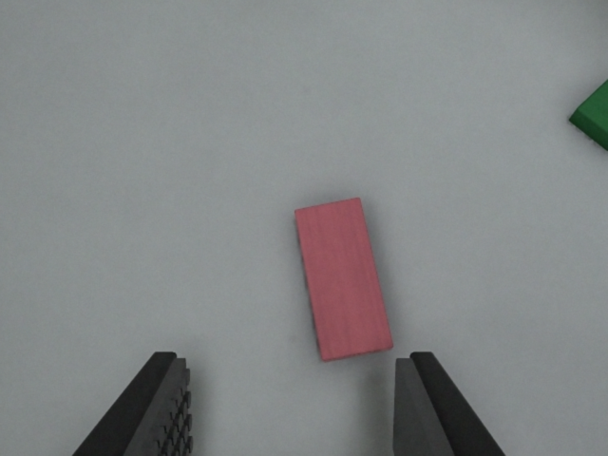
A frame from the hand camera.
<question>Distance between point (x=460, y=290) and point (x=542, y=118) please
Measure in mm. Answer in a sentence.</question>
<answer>It's about 59 mm.</answer>
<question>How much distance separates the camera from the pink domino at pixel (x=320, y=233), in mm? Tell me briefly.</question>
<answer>Estimated at 154 mm.</answer>
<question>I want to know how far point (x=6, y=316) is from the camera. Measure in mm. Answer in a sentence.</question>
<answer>I'd say 163 mm.</answer>
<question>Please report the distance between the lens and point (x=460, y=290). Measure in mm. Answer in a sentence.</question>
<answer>It's 154 mm away.</answer>
